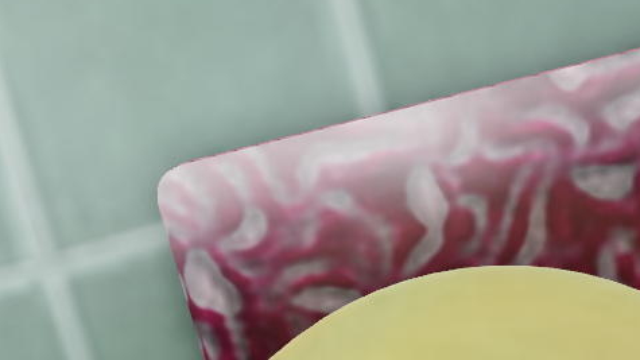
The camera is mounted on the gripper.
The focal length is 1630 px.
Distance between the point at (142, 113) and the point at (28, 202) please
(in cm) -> 1.6
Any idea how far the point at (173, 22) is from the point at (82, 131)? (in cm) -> 1.5
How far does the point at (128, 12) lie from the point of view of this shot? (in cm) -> 17.0
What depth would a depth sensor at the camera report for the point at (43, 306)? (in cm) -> 17.7
